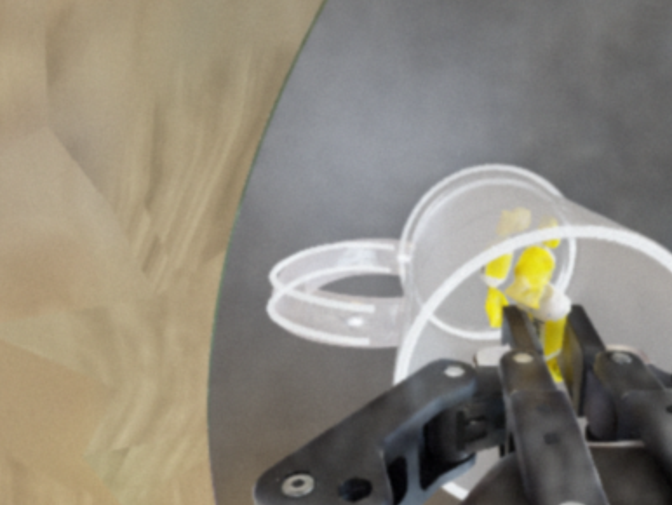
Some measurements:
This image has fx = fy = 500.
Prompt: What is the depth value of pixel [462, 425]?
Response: approx. 4.4 inches

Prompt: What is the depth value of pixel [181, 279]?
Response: approx. 45.2 inches

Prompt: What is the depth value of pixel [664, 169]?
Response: approx. 9.7 inches

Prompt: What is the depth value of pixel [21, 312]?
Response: approx. 48.7 inches

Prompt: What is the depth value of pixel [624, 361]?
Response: approx. 4.3 inches

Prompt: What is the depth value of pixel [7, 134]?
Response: approx. 45.0 inches

